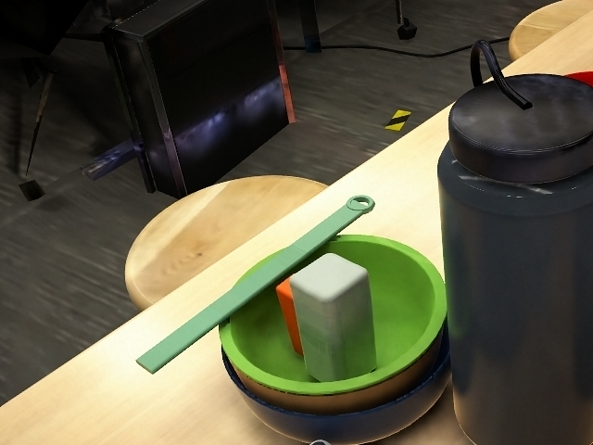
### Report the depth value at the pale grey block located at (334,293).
52.3 centimeters

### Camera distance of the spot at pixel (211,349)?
66.4 centimeters

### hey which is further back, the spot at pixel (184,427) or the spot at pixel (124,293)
The spot at pixel (124,293)

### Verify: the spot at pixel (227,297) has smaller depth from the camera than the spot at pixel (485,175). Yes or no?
No

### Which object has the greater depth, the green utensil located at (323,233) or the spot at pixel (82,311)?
The spot at pixel (82,311)

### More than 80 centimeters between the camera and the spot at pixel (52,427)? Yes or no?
No

